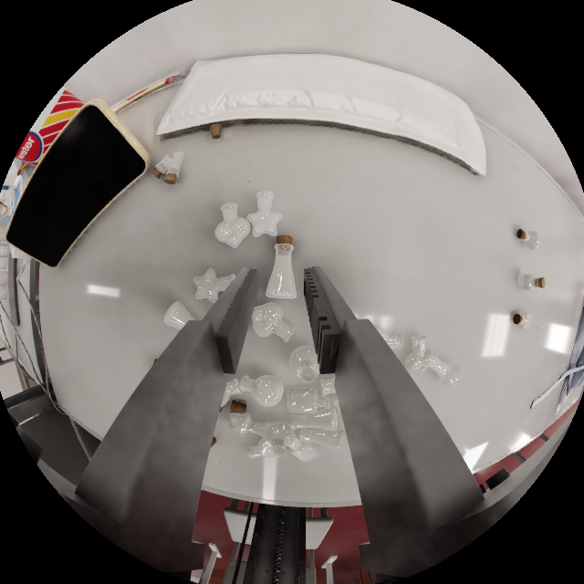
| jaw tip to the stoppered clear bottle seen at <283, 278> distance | 0.8 cm |
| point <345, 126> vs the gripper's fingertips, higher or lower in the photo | higher |
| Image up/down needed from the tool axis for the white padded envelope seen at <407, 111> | up |
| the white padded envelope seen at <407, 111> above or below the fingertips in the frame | above |
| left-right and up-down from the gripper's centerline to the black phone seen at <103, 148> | 12.2 cm to the left and 9.2 cm up |
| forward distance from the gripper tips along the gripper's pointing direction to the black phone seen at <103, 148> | 2.1 cm |
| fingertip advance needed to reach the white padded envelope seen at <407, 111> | 3.7 cm |
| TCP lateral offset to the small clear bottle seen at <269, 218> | 0.6 cm to the left |
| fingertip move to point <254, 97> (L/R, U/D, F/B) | 1.9 cm to the left, 11.5 cm up and 4.8 cm forward |
